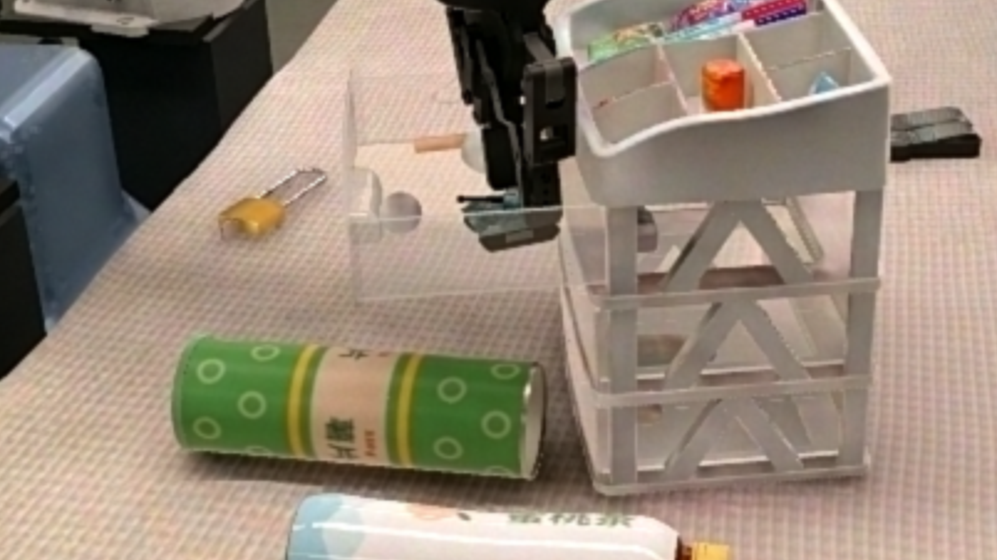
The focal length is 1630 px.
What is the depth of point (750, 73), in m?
0.903
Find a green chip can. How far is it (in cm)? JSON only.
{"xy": [492, 400], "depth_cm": 90.1}
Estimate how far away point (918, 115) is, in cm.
133.9
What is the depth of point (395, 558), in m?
0.795
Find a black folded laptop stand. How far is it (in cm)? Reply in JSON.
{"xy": [951, 140], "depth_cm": 129.7}
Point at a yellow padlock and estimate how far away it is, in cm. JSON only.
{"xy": [241, 216], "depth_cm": 120.2}
